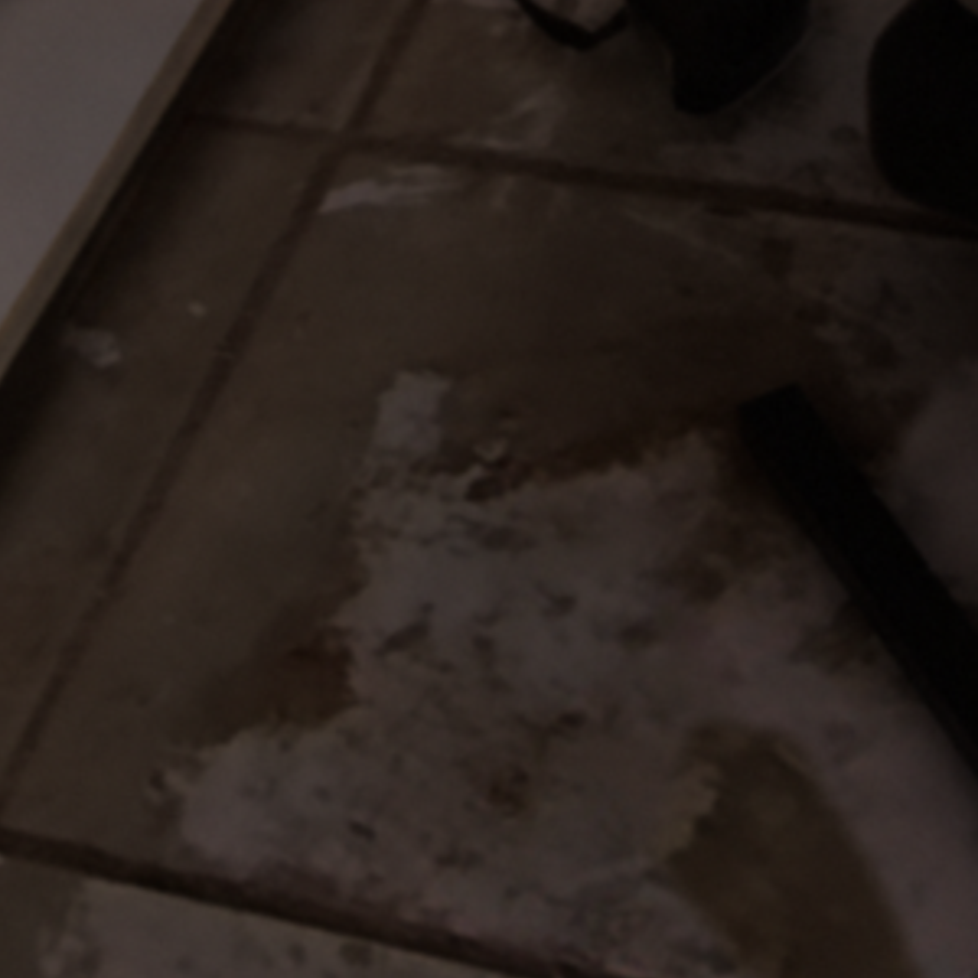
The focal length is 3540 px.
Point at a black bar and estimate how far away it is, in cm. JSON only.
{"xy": [904, 621], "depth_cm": 98.9}
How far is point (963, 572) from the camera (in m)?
1.018
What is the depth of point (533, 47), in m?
1.206
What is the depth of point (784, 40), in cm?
115.2
